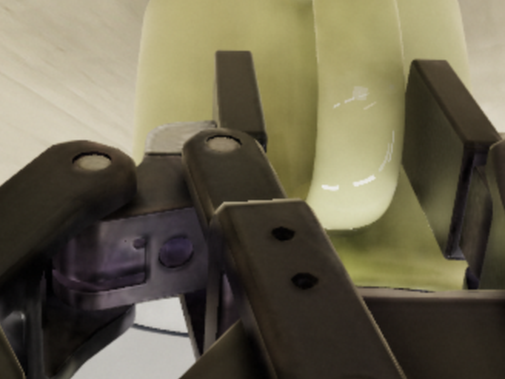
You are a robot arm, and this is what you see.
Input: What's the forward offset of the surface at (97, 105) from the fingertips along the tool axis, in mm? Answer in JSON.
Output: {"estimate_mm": 141}
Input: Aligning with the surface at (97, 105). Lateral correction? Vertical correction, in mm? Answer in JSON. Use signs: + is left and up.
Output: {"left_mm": 60, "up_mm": -67}
